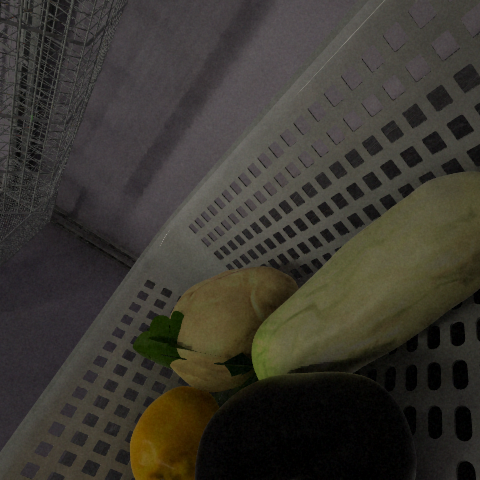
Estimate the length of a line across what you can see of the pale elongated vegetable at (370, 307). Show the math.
Physical span ≈ 4.7 cm
Opposite edges: (332, 256), (399, 345)
Span in the image = √((399 − 332)² + (345 − 256)²) = 111 px
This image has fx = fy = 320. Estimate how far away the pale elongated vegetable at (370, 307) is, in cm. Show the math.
Depth = focal length × physical span ÷ span in the image = 320 × 4.7 ÷ 111 = 13.5 cm
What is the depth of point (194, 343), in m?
0.17
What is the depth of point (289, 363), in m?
0.14
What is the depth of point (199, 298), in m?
0.19
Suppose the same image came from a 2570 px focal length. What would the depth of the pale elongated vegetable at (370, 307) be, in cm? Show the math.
Depth = focal length × physical span ÷ span in the image = 2570 × 4.7 ÷ 111 = 108.8 cm
